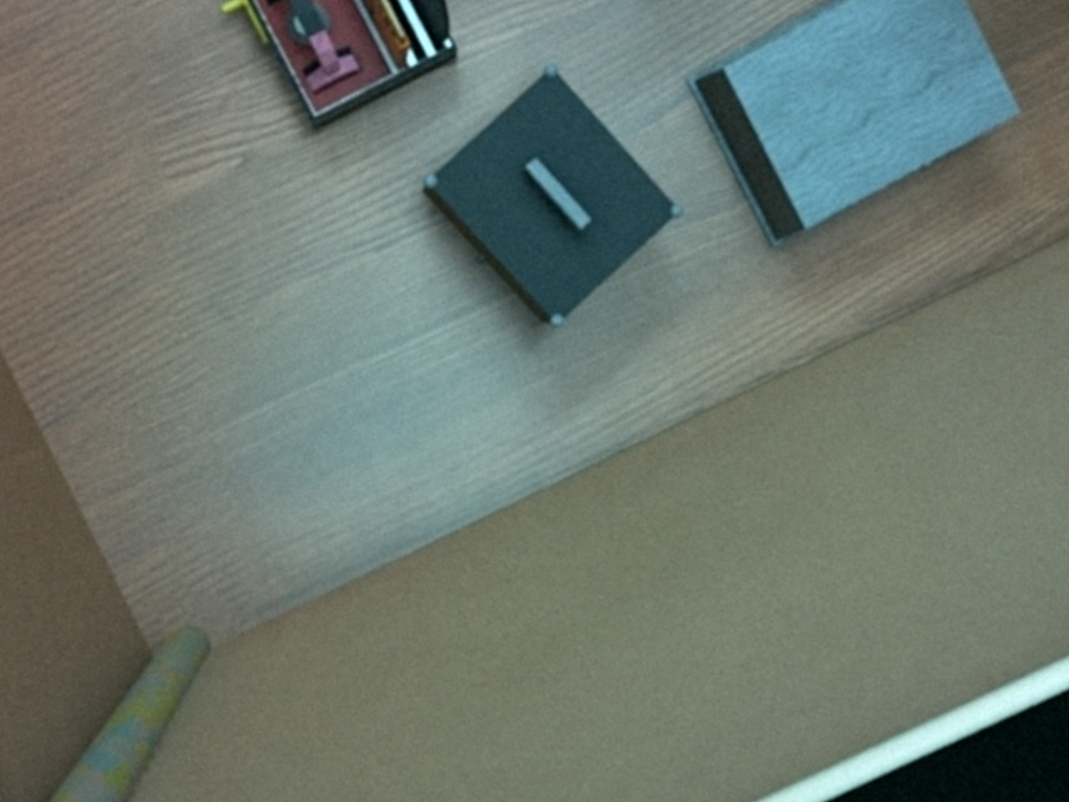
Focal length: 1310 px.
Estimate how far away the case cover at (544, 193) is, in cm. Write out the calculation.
Actual size ≈ 15.9 cm
Edges: (484, 128), (614, 270)
Apparent size = √((614 - 484)² + (270 - 128)²) = 193 px
Distance from the camera = focal length · actual size / apparent size = 1310 · 15.9 / 193 = 107.9 cm
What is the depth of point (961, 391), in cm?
87.7
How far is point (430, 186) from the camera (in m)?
1.070
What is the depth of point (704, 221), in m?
1.198
